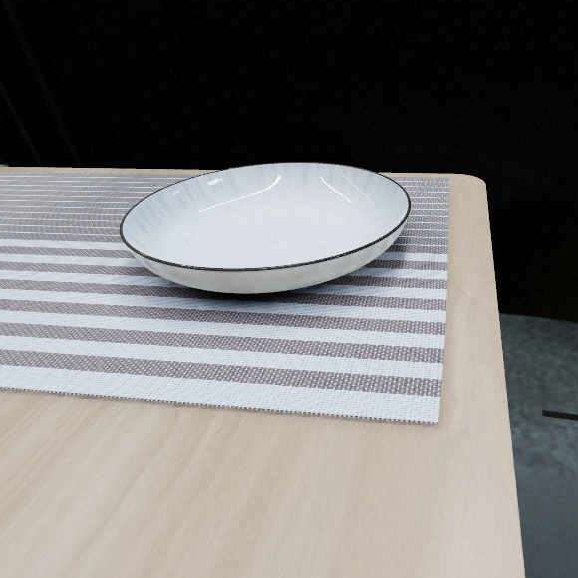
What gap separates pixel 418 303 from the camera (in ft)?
0.933

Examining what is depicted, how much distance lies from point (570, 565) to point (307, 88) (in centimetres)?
120.9

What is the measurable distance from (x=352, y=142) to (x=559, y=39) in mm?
565

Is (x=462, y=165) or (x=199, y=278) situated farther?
(x=462, y=165)

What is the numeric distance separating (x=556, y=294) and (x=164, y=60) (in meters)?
1.222

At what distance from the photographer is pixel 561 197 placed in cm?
123.4

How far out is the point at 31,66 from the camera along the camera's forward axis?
1.619m

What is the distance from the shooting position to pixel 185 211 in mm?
397

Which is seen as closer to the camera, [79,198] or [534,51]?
[79,198]

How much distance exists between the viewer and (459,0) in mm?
1143

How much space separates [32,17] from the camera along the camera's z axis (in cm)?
150.3

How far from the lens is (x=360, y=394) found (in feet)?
0.747

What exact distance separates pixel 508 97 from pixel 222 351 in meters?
1.155

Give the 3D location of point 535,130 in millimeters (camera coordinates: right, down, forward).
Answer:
(586, -377, 1201)

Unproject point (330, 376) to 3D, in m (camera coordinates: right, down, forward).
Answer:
(0.019, 0.039, 0.240)

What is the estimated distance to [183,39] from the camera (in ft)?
4.715

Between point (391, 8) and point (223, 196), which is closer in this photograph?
point (223, 196)
